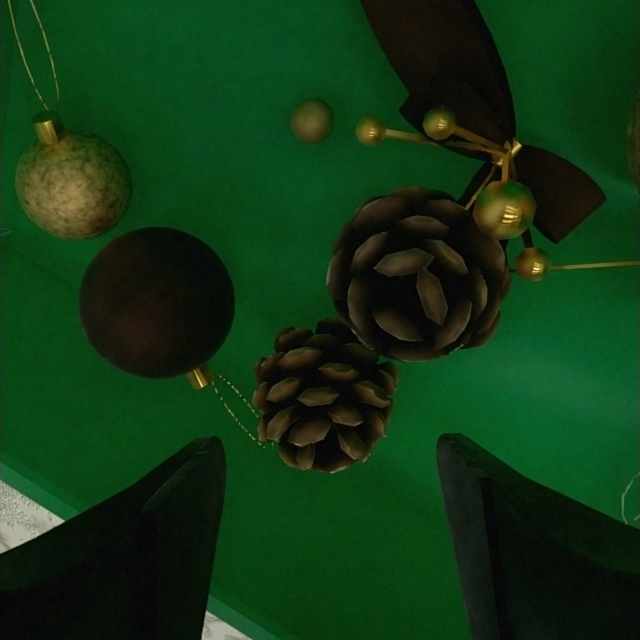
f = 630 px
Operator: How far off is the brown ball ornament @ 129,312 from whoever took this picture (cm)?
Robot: It's about 14.6 cm away.
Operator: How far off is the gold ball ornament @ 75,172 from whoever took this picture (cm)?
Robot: It's about 14.8 cm away.
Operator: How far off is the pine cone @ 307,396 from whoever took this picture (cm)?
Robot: It's about 14.8 cm away.
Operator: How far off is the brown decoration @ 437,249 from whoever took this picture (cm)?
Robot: It's about 11.6 cm away.
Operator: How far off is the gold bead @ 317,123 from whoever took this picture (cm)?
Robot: It's about 13.4 cm away.
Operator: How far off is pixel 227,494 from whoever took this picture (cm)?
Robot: It's about 17.7 cm away.
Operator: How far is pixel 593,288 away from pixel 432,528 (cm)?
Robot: ~9.5 cm
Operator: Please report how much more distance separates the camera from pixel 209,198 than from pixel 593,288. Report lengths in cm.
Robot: Depth difference is 2.3 cm.
